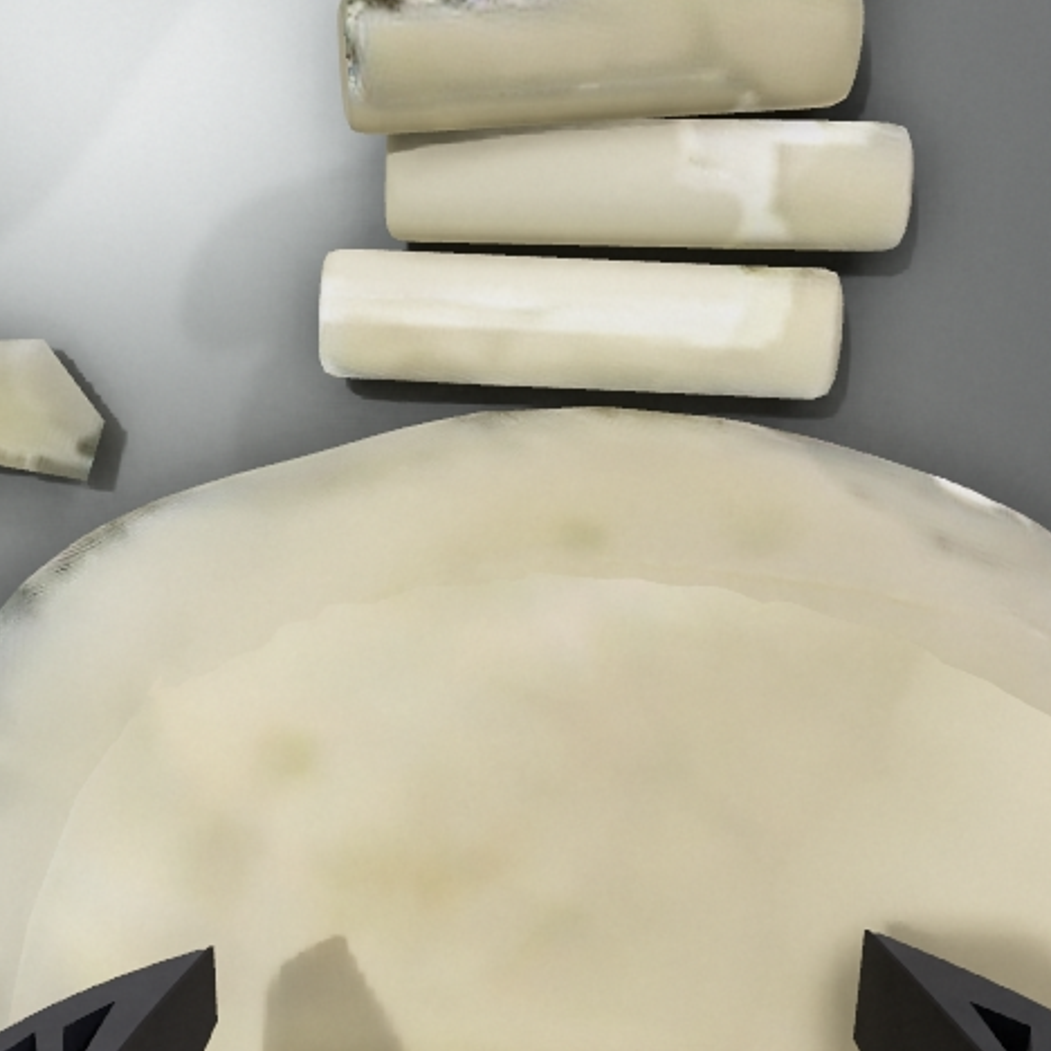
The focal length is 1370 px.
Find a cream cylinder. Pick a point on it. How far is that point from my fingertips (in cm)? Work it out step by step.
Where the fingertips would meet: pixel (534, 983), depth ≈ 16.8 cm
Cream cylinder: pixel (569, 46), depth ≈ 19.9 cm
Ahead = object depth − fingertip depth = 19.9 − 16.8 = 3.1 cm
Right of the fingertips ≈ 0.7 cm
Down from the fingertips ≈ -12.6 cm
Straight-line distance = √(ahead² + right² + down²) = √(3.1² + 0.7² + (-12.6)²) = 13.0 cm
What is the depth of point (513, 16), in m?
0.197
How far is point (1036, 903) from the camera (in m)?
0.202
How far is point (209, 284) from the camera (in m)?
0.230
